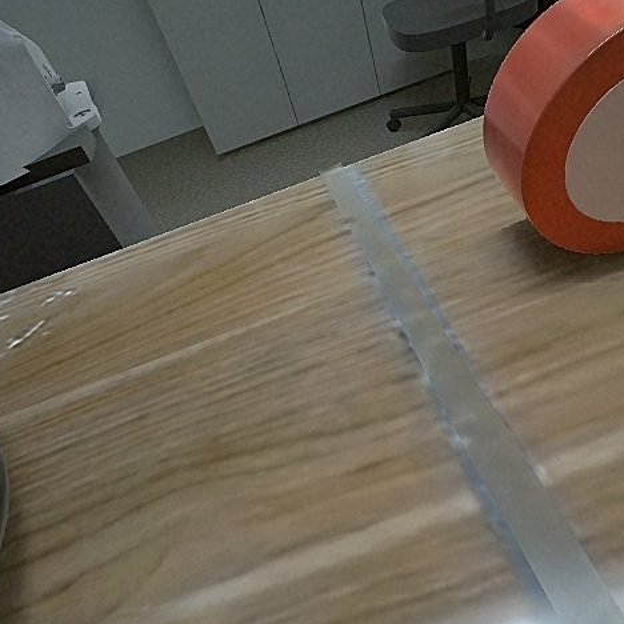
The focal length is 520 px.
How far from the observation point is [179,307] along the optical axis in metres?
0.265

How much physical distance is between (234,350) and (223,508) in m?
0.072

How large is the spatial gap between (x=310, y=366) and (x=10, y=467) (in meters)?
0.130

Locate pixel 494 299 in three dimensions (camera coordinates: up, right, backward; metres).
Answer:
(0.005, 0.074, -0.209)

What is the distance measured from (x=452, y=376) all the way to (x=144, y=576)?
0.399 feet

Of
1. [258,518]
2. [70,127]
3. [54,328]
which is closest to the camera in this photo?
[258,518]

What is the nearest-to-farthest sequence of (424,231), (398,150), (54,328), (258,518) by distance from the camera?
(258,518)
(424,231)
(54,328)
(398,150)

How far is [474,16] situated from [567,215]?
5.363ft

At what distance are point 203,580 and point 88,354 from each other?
0.136 meters

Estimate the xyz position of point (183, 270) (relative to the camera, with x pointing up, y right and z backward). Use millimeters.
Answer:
(23, -70, -288)

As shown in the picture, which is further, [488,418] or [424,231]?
[424,231]

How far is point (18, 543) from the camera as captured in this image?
0.635ft

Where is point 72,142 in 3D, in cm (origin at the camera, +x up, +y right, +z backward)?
(14.5, -20.3, -44.9)

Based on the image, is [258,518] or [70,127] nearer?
[258,518]

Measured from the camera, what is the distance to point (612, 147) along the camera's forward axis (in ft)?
0.568

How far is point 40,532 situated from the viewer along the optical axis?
194 millimetres

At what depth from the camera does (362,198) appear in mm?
288

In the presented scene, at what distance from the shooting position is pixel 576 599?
0.432ft

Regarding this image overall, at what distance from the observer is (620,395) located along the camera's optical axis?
0.165 meters

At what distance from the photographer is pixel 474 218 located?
248 millimetres

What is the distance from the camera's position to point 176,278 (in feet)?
0.931

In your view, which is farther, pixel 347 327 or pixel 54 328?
pixel 54 328
